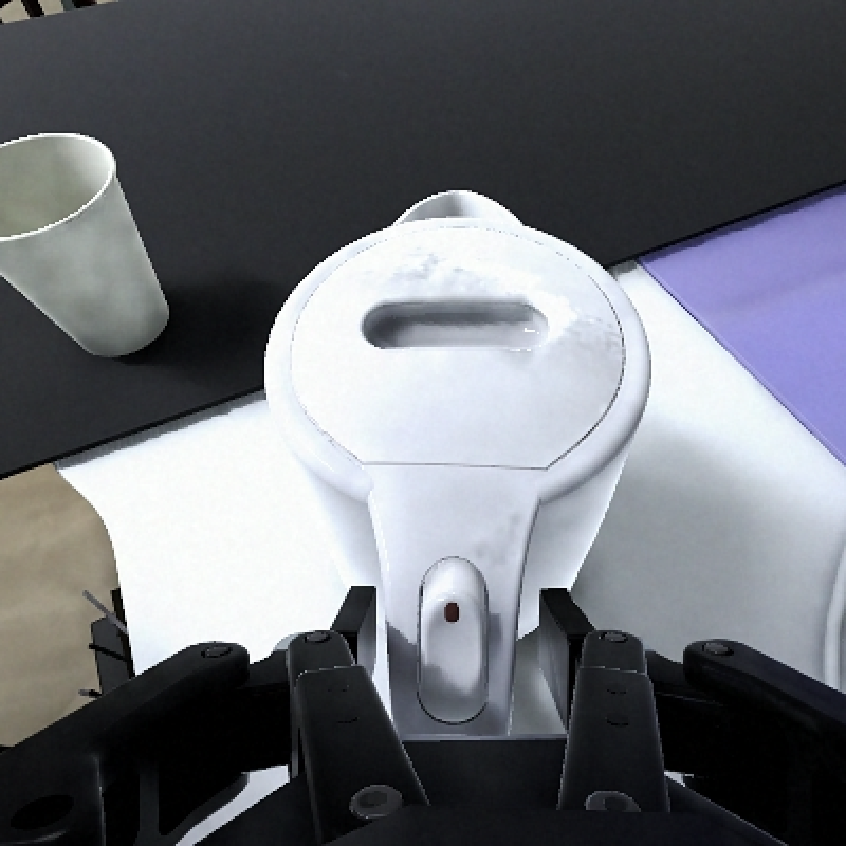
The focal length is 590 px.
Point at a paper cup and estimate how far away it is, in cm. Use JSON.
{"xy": [70, 242], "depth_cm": 30.2}
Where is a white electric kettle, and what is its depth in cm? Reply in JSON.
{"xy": [415, 481], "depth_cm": 15.9}
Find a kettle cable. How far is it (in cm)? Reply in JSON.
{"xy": [836, 622], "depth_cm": 27.5}
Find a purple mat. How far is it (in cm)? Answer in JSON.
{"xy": [842, 286], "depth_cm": 40.4}
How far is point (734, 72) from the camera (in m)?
0.54
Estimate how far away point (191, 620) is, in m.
0.30
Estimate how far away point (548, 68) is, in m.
0.55
